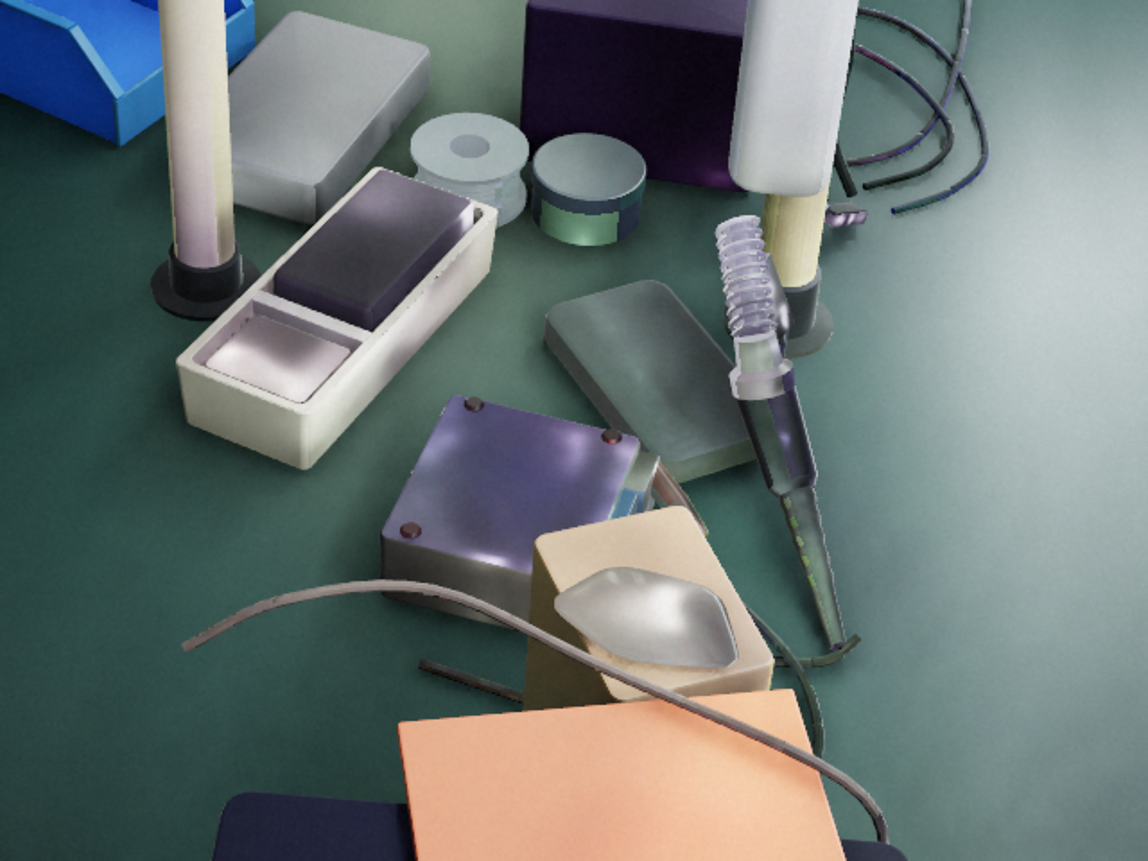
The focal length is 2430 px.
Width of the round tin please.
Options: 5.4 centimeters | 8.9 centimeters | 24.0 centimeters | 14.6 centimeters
5.4 centimeters
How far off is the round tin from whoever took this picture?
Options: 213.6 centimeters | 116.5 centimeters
116.5 centimeters
